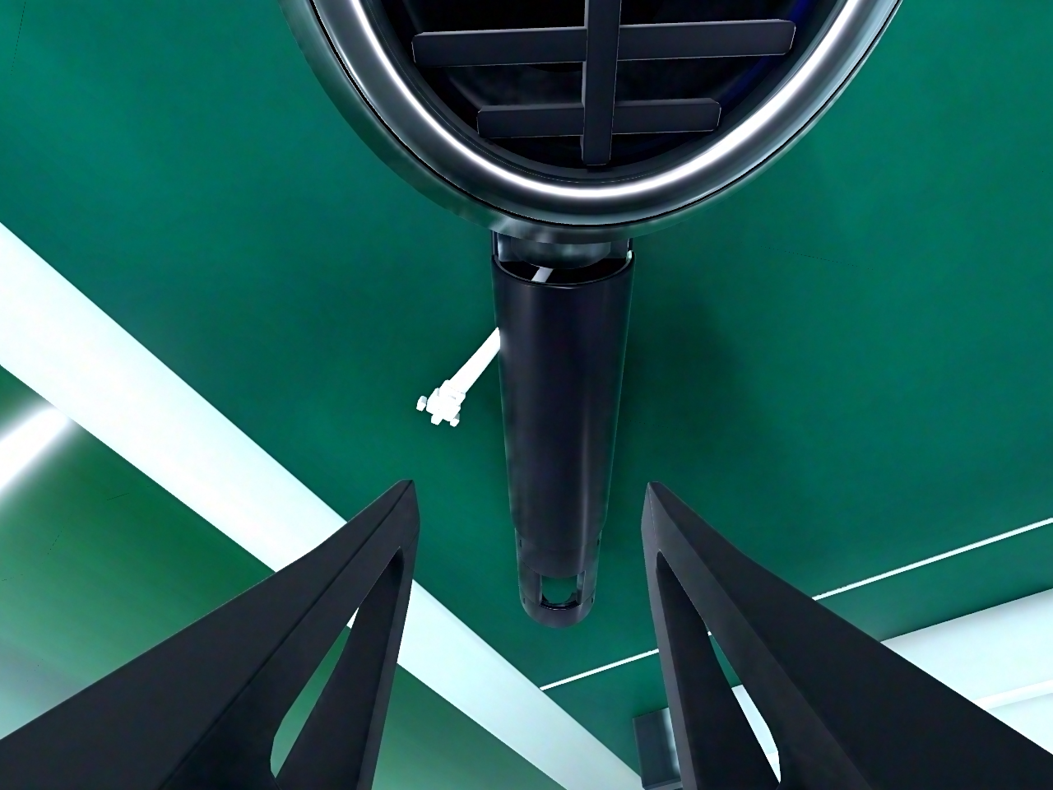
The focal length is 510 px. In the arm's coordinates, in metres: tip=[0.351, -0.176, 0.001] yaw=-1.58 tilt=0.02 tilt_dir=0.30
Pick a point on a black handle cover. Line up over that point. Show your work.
Black handle cover: pixel (543, 410)
Spot straight below the gripper: (532, 425)
Gap right in the picture ≈ 0.004 m
Gap up in the picture ≈ 0.007 m
Picture right, in the arm's axes = (cos(yaw), sin(yaw)) = (cos(-1.58), sin(-1.58)) = (-0.009, -1.000)
Picture up, in the arm's axes = (-sin(yaw), cos(yaw)) = (1.000, -0.009)
Move = gap right * picture right + gap up * picture up = 0.004 * (-0.009, -1.000) + 0.007 * (1.000, -0.009) = (0.007, -0.004) m
Goal = tip + move = (0.351, -0.176) + (0.007, -0.004) = (0.358, -0.180) m
Distance to move = sqrt(0.007^2 + (-0.004)^2) = 0.008 m
Lined up before the move (within 0.02 m)? 0.008 < 0.02, so yes
